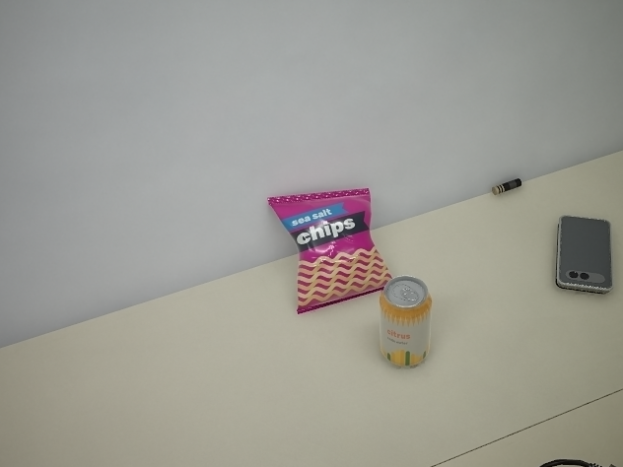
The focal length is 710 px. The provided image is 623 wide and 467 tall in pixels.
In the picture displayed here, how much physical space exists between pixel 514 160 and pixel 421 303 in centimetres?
41.6

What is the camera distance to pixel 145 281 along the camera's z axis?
1.028 meters

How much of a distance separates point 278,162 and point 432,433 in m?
0.411

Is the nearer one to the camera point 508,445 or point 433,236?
point 508,445

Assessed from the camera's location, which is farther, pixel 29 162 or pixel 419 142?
pixel 419 142

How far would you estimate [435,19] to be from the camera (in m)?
0.933

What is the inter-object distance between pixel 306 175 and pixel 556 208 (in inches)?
16.50

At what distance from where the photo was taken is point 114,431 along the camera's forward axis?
34.85 inches

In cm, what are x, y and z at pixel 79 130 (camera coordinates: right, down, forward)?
(-27.8, -12.3, 84.8)

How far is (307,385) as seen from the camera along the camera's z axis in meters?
0.914

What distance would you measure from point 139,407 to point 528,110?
720mm

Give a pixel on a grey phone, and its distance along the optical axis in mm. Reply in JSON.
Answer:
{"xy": [581, 246], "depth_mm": 1037}

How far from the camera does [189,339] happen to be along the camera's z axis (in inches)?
38.89

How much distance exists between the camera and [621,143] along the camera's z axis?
1.226 metres

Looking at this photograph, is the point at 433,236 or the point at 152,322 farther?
the point at 433,236

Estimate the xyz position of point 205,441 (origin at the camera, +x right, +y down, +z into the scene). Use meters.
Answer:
(-0.129, 0.254, 0.864)

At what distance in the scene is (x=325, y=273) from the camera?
3.194 feet

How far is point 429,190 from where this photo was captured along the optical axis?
1.126 m
